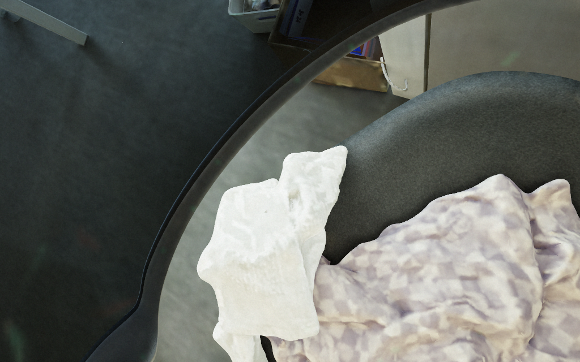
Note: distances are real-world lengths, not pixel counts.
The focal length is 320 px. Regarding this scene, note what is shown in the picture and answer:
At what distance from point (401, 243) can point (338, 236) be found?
8.3 cm

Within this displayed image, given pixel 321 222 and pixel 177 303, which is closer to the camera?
pixel 321 222

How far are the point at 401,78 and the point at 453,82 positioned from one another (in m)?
0.61

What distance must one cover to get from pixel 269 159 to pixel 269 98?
1.00 meters

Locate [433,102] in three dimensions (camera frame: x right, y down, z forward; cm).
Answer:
(15.6, -8.6, 34.8)

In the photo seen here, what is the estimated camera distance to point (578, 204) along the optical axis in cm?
28.6

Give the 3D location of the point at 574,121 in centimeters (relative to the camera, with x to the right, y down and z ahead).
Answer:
(25.3, -5.3, 28.5)

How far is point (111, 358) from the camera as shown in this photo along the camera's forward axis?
0.813ft

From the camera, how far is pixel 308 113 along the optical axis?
1194 millimetres

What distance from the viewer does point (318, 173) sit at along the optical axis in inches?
14.16

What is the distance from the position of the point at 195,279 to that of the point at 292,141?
2.315ft

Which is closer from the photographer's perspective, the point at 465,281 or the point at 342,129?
the point at 465,281

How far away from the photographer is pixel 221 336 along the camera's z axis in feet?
1.21

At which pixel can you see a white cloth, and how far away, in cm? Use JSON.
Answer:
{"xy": [284, 240], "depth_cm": 30.2}

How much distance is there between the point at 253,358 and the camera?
0.34 metres

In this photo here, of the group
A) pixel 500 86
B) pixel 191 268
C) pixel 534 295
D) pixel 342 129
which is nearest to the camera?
pixel 534 295

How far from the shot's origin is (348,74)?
101.5cm

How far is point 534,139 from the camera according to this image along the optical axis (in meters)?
0.30
